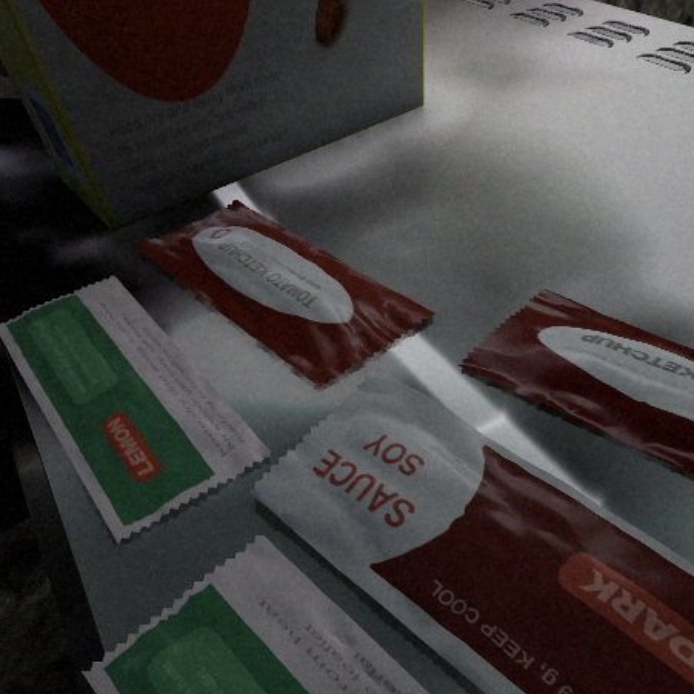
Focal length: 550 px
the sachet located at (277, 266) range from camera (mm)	162
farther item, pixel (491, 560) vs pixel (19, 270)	pixel (19, 270)
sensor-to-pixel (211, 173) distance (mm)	210
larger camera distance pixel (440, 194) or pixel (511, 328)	pixel (440, 194)
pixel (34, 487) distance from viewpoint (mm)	116
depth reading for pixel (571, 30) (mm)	302
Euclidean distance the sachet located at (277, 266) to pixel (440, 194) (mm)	64
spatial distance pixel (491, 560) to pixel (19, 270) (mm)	168
